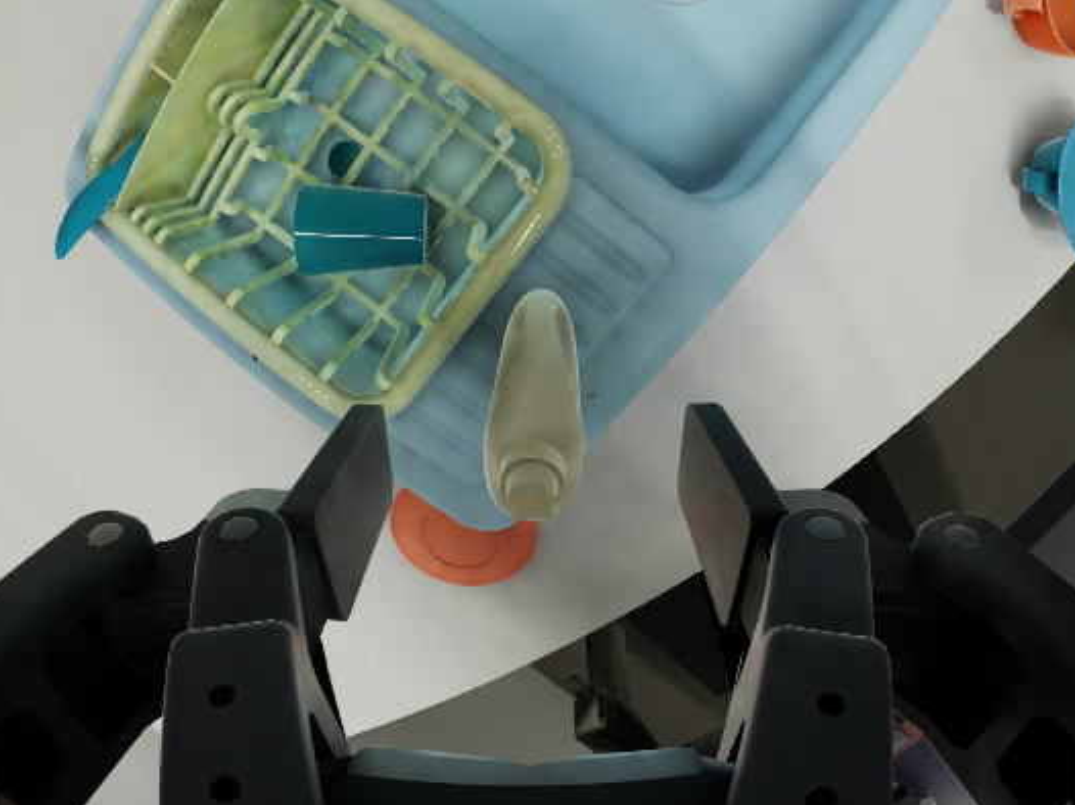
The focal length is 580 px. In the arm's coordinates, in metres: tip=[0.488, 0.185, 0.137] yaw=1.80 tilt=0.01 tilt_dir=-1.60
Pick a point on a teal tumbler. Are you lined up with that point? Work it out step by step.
Teal tumbler: pixel (387, 227)
Where the gripper would land: (539, 367)
Offset right in the image ≈ -0.063 m
Offset up in the image ≈ 0.027 m
Image right, in the arm's axes = (cos(yaw), sin(yaw)) = (cos(1.80), sin(1.80)) = (-0.227, 0.974)
Image up, in the arm's axes = (-sin(yaw), cos(yaw)) = (-0.974, -0.227)
Move = offset right × image right + offset up × image up = -0.063 × (-0.227, 0.974) + 0.027 × (-0.974, -0.227) = (-0.012, -0.067) m
Target = tip + move = (0.488, 0.185) + (-0.012, -0.067) = (0.476, 0.118) m
Length of the move = √((-0.012)² + (-0.067)²) = 0.068 m
Lined up (within 0.02 m)? 0.068 ≥ 0.02, so no
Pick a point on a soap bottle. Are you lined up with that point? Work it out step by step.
Soap bottle: pixel (546, 413)
Where the gripper would land: (539, 367)
Offset right in the image ≈ 0.002 m
Offset up in the image ≈ -0.010 m
Image right, in the arm's axes = (cos(yaw), sin(yaw)) = (cos(1.80), sin(1.80)) = (-0.227, 0.974)
Image up, in the arm's axes = (-sin(yaw), cos(yaw)) = (-0.974, -0.227)
Move = offset right × image right + offset up × image up = 0.002 × (-0.227, 0.974) + (-0.010) × (-0.974, -0.227) = (0.009, 0.004) m
Target = tip + move = (0.488, 0.185) + (0.009, 0.004) = (0.497, 0.189) m
Length of the move = √(0.009² + 0.004²) = 0.010 m
Lined up (within 0.02 m)? 0.010 < 0.02, so yes
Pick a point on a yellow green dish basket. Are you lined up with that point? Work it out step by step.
Yellow green dish basket: pixel (219, 41)
Where the gripper would land: (539, 367)
Offset right in the image ≈ -0.130 m
Offset up in the image ≈ 0.108 m
Image right, in the arm's axes = (cos(yaw), sin(yaw)) = (cos(1.80), sin(1.80)) = (-0.227, 0.974)
Image up, in the arm's axes = (-sin(yaw), cos(yaw)) = (-0.974, -0.227)
Move = offset right × image right + offset up × image up = -0.130 × (-0.227, 0.974) + 0.108 × (-0.974, -0.227) = (-0.076, -0.151) m
Target = tip + move = (0.488, 0.185) + (-0.076, -0.151) = (0.412, 0.034) m
Length of the move = √((-0.076)² + (-0.151)²) = 0.169 m
Lined up (within 0.02 m)? 0.169 ≥ 0.02, so no
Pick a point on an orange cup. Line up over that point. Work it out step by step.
Orange cup: pixel (1037, 11)
Where the gripper would land: (539, 367)
Offset right in the image ≈ 0.296 m
Offset up in the image ≈ 0.172 m
Image right, in the arm's axes = (cos(yaw), sin(yaw)) = (cos(1.80), sin(1.80)) = (-0.227, 0.974)
Image up, in the arm's axes = (-sin(yaw), cos(yaw)) = (-0.974, -0.227)
Move = offset right × image right + offset up × image up = 0.296 × (-0.227, 0.974) + 0.172 × (-0.974, -0.227) = (-0.235, 0.249) m
Target = tip + move = (0.488, 0.185) + (-0.235, 0.249) = (0.253, 0.434) m
Length of the move = √((-0.235)² + 0.249²) = 0.342 m
Already lined up (within 0.02 m)? 0.342 ≥ 0.02, so no
